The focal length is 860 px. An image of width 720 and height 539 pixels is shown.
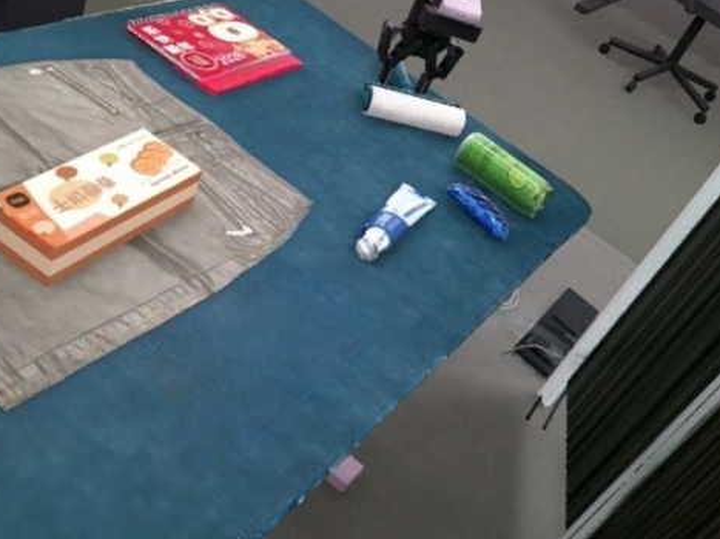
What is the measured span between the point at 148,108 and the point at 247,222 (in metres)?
0.229

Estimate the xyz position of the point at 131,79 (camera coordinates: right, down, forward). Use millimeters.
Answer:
(-303, -253, 1149)

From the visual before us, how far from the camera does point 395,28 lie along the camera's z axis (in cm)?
132.5

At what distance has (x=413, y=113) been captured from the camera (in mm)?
1317

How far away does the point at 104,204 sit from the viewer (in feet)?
2.853

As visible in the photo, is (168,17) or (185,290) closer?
(185,290)

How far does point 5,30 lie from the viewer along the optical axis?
1.267 m

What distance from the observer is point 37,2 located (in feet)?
4.203

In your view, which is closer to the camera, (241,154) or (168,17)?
(241,154)

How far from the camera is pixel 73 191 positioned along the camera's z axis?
0.866 meters

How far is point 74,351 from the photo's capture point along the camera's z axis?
785 mm

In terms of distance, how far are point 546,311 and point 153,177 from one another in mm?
1669

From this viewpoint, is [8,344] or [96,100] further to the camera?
[96,100]

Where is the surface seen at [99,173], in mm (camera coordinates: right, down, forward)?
(-272, -101, 902)

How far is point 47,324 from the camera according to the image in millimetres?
797

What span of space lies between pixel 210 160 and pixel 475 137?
412mm

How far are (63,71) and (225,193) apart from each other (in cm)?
27.6
